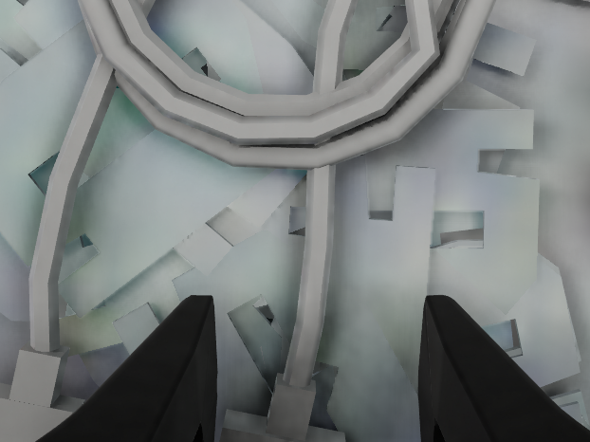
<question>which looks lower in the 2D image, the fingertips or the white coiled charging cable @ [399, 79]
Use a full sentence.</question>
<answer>The fingertips are lower in the 2D image.</answer>
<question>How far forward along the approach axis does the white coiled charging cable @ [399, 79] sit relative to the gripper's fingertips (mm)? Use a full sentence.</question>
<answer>Along the gripper's pointing direction, the white coiled charging cable @ [399, 79] lies ahead of the fingertips by 13 millimeters.</answer>
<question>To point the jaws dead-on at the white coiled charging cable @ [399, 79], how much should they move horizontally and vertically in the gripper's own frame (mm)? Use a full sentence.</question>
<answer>To line the gripper up with the white coiled charging cable @ [399, 79] in its own frame, it should move 10 millimeters to the right and 27 millimeters up.</answer>
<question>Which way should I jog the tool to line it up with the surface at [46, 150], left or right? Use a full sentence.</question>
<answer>Measured against the claw, the surface at [46, 150] lies left.</answer>
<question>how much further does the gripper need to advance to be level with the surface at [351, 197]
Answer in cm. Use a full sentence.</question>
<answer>Depth-wise, along the approach, the surface at [351, 197] lies in front of the fingers by 1.5 centimeters.</answer>
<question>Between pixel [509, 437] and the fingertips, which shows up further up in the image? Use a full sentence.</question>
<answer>The fingertips are further up in the image.</answer>
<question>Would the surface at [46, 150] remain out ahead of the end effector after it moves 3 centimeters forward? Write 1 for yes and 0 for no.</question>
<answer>0</answer>
